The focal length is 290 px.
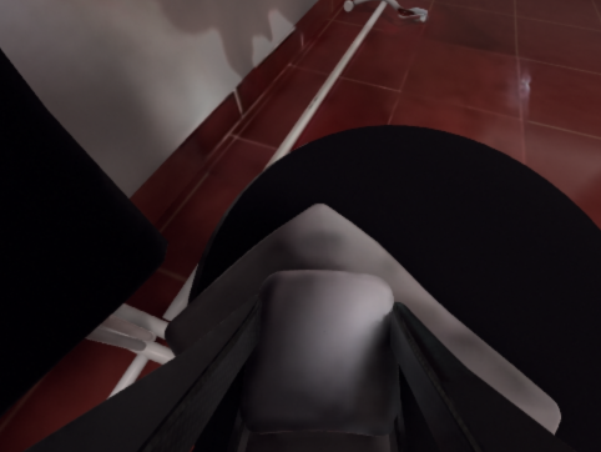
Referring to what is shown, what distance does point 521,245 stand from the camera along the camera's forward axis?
15.2 centimetres

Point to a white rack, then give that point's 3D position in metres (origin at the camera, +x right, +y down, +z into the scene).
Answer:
[119,327], at (-0.225, 0.122, 0.444)

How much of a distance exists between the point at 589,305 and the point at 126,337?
1.696ft

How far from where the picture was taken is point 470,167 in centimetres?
17.9

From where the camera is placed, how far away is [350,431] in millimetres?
80

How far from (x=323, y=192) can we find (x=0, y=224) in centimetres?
13.7

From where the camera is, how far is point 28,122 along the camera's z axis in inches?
4.40

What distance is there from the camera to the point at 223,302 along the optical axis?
0.449ft

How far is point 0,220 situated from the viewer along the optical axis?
119mm

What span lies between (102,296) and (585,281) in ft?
0.847

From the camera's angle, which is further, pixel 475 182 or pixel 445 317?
pixel 475 182

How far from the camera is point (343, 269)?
0.137 m

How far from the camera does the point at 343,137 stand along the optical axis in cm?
20.3

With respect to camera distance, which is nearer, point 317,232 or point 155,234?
point 317,232

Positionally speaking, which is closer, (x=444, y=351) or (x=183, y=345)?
(x=444, y=351)

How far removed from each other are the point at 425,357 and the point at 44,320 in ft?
0.553

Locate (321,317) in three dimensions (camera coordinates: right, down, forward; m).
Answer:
(0.008, 0.025, 0.089)

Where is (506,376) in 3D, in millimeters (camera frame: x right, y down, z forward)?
(82, 57, 110)
